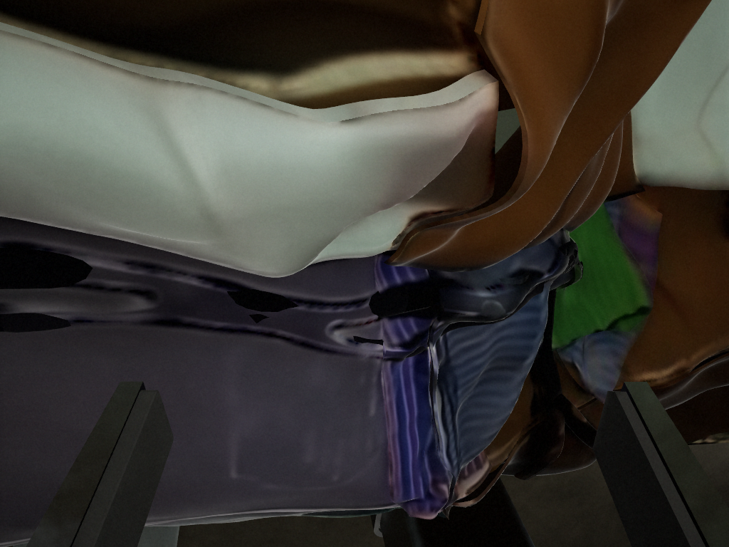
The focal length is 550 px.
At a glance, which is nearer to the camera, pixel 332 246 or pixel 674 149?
pixel 332 246

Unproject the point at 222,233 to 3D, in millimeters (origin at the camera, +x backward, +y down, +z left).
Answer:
(-130, -9, 34)

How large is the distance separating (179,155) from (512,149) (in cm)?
11.7

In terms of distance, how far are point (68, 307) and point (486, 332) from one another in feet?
0.658

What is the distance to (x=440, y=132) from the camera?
0.447 ft

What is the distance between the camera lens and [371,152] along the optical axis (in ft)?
0.439

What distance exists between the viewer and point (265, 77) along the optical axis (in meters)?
0.128

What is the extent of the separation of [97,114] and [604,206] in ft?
1.103

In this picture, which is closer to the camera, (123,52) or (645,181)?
(123,52)

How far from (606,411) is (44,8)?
12.9 centimetres

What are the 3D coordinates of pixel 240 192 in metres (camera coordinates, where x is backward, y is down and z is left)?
(-0.125, -0.018, 0.028)

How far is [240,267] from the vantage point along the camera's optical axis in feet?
0.553

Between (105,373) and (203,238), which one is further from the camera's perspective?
(105,373)

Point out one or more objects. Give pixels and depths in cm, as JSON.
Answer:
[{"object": "black cord", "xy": [544, 365], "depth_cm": 35.7}]

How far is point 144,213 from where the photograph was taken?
0.122 meters

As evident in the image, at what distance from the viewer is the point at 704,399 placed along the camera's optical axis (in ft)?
1.702

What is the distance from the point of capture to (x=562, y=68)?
0.152 meters

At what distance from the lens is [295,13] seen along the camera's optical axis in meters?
0.130
